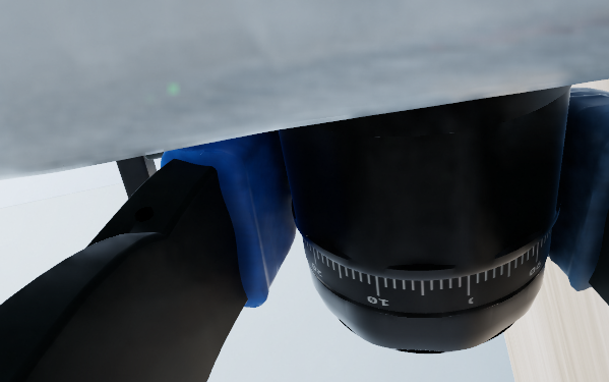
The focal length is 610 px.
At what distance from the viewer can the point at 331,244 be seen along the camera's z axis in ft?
0.299

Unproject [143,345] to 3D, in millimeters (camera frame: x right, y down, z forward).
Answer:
(-19, 18, 72)

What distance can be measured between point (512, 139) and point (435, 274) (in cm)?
2.1

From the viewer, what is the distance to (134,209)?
3.16 inches

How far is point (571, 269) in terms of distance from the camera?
0.324 feet

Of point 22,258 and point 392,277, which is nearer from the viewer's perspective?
point 392,277

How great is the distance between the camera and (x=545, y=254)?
0.310ft

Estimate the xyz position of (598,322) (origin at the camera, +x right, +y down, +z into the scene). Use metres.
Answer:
(0.148, 0.066, 0.305)

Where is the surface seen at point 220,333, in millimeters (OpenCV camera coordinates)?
(-13, 22, 96)

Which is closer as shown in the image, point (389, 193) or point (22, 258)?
point (389, 193)

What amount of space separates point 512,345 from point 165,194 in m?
0.393

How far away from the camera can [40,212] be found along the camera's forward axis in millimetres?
1419

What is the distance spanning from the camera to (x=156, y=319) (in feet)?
0.245

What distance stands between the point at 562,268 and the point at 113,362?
74 millimetres

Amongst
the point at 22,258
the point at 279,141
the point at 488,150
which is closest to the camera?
the point at 488,150

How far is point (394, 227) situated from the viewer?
0.082 metres

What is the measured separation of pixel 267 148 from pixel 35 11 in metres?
0.056

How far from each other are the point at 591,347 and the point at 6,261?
137.3cm

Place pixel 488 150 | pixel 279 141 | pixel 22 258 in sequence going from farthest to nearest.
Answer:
pixel 22 258 > pixel 279 141 > pixel 488 150

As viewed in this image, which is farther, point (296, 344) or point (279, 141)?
point (296, 344)

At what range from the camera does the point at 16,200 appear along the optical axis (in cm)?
164.8

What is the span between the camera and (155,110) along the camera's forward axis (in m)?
0.045
